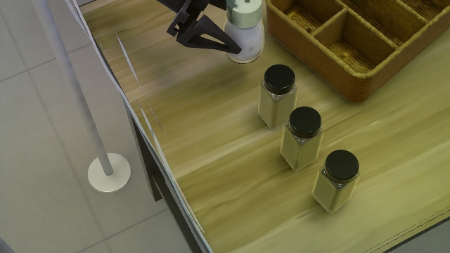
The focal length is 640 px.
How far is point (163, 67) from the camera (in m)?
1.02
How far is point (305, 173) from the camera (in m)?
0.92
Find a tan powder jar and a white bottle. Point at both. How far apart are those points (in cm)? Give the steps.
Tan powder jar: pixel (305, 149), depth ≈ 87.0 cm
White bottle: pixel (245, 36), depth ≈ 88.2 cm
Offset across the image ≈ 17.5 cm
Depth offset = 88.2 - 87.0 = 1.2 cm
Distance = sqrt(offset across the image^2 + depth offset^2) = sqrt(17.5^2 + 1.2^2) = 17.5 cm
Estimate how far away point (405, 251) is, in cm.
163.7
